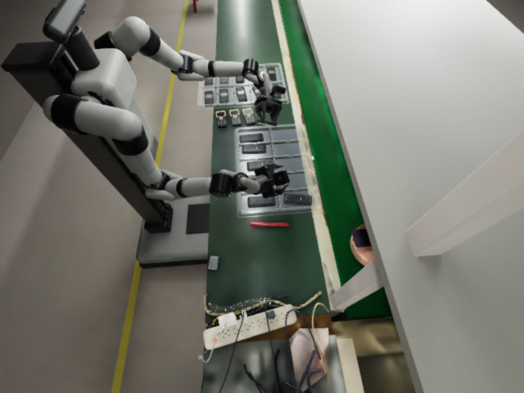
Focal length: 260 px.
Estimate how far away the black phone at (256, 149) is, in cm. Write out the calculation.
Actual size ≈ 11.0 cm
Edge pixels: (241, 149), (266, 149)
Size in pixels = 266 - 241 = 25 px
Distance from the camera = focal length · actual size / size in pixels = 260 · 11.0 / 25 = 114.4 cm
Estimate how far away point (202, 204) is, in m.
1.62
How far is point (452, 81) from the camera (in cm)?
57.3
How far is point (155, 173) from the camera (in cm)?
84.3
